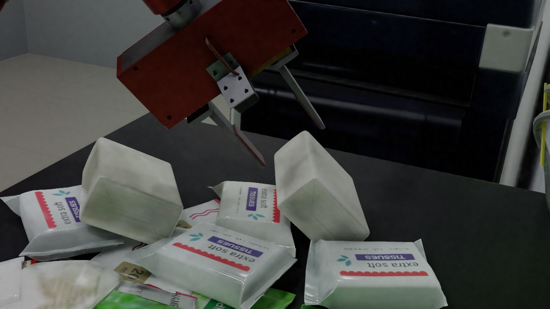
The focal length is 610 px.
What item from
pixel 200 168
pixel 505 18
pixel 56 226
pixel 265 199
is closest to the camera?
pixel 56 226

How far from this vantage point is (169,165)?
2.203ft

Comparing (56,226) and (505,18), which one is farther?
(505,18)

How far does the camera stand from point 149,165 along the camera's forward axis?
0.638 metres

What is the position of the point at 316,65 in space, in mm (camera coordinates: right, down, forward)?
(87, -187, 1275)

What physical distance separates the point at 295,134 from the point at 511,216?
638mm

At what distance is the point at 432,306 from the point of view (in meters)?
0.529

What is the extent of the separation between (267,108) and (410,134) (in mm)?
309

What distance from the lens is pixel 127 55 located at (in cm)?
56.4

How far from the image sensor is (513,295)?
1.855 feet

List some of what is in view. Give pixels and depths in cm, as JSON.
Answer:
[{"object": "white rectangular block", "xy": [311, 202], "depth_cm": 57.1}]

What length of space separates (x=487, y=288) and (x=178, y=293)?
28.9cm

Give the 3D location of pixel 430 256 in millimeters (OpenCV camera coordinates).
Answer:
(158, 104, 618)

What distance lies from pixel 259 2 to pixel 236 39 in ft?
0.129

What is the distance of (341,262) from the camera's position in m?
0.543

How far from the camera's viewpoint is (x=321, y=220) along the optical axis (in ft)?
1.900

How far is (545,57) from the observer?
1575mm

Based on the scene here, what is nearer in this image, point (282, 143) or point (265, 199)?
point (265, 199)
